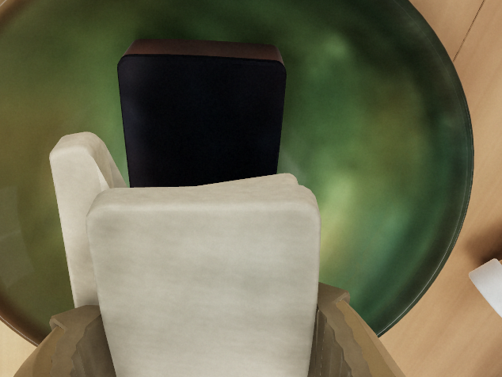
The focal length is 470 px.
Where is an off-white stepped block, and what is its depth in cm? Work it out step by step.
Position in the image: (212, 355)
Edges: (72, 293), (317, 293)
Size in the image = 317 - 72 = 245 px
Physical size ≈ 6.6 cm
Depth = focal length × physical size / size in the image = 470 × 6.6 / 245 = 12.7 cm
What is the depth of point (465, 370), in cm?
31.4
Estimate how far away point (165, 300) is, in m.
0.12
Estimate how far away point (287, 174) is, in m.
0.12
